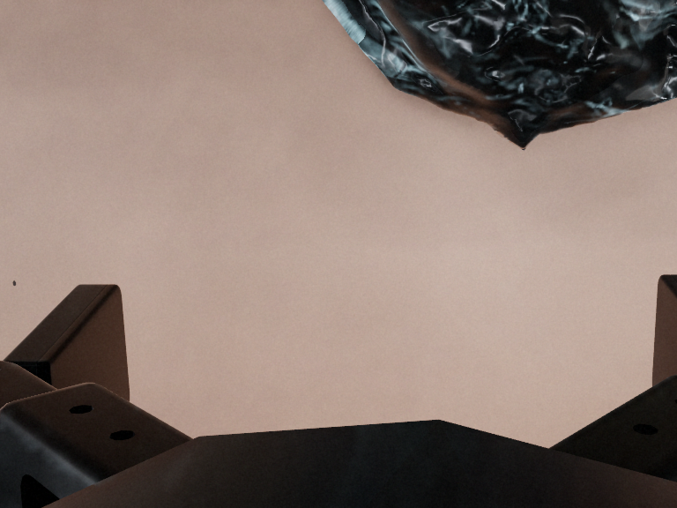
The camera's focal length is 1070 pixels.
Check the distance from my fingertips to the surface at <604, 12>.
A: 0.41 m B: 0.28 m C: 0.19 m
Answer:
A
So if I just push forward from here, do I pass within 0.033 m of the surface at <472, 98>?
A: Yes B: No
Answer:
B
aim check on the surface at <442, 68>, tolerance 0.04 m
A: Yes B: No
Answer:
A
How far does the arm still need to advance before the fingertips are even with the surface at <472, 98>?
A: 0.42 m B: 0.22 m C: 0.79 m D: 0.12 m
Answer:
A
